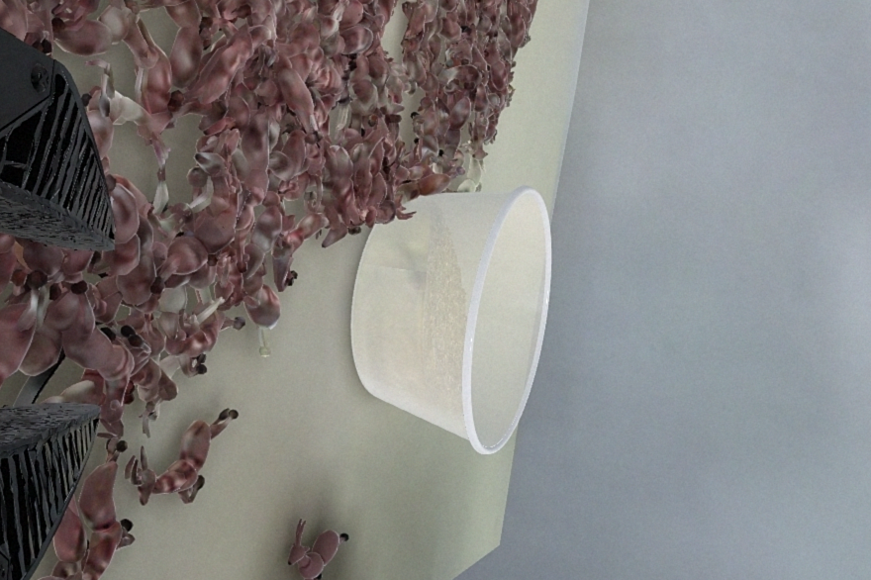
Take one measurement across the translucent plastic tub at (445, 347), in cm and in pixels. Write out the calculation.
Physical span: about 12.1 cm
Edge pixels: (433, 423), (466, 192)
Span in pixels = sqrt((466 - 433)^2 + (423 - 192)^2) = 233 px
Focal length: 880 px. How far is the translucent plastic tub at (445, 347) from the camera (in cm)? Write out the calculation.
Distance from the camera = focal length * physical span / span in pixels = 880 * 12.1 / 233 = 45.7 cm
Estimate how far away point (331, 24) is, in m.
0.345
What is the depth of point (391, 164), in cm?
44.7
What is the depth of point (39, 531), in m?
0.157
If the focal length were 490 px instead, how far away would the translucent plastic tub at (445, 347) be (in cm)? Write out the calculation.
Distance from the camera = focal length * physical span / span in pixels = 490 * 12.1 / 233 = 25.4 cm
